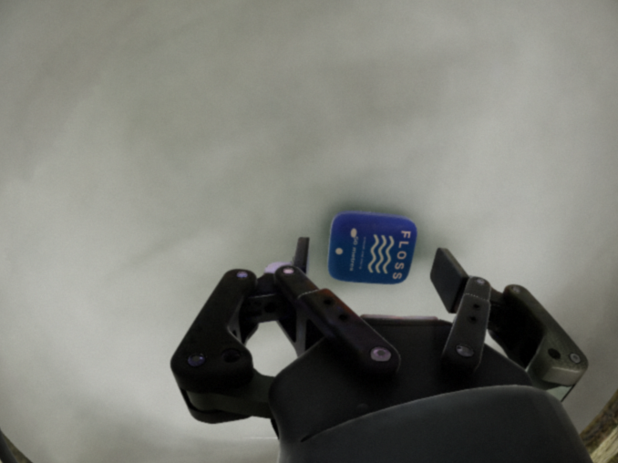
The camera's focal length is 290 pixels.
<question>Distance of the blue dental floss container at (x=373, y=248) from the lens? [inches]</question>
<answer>From the viewpoint of this photo, the blue dental floss container at (x=373, y=248) is 6.5 inches away.</answer>
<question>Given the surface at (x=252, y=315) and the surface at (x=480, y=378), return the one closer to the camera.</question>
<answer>Of the surface at (x=252, y=315) and the surface at (x=480, y=378), the lower depth value goes to the surface at (x=480, y=378).</answer>
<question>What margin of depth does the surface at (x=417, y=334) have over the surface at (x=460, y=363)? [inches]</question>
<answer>The difference in camera distance, the surface at (x=417, y=334) minus the surface at (x=460, y=363), is 0.8 inches.</answer>
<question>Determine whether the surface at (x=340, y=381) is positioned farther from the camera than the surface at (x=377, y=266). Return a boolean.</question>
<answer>False</answer>
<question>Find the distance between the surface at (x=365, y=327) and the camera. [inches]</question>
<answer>In this image, the depth of the surface at (x=365, y=327) is roughly 3.2 inches.</answer>
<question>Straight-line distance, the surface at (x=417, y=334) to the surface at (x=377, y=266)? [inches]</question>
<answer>The distance from the surface at (x=417, y=334) to the surface at (x=377, y=266) is 3.3 inches.</answer>
